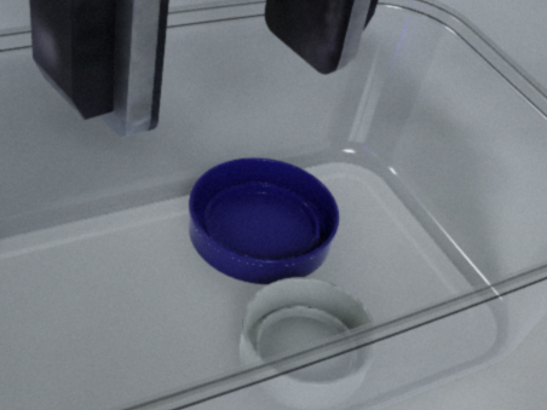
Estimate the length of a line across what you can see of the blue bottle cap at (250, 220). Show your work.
True span ≈ 4.2 cm
Opposite edges: (188, 220), (338, 220)
Span in pixels = 338 - 188 = 150 px
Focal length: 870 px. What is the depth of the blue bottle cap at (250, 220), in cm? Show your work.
Depth = focal length · true span / span in pixels = 870 · 4.2 / 150 = 24.4 cm
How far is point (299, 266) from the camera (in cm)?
23.1
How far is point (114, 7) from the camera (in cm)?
13.1
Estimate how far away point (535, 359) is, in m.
0.233
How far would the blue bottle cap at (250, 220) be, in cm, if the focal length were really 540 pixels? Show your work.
Depth = focal length · true span / span in pixels = 540 · 4.2 / 150 = 15.1 cm
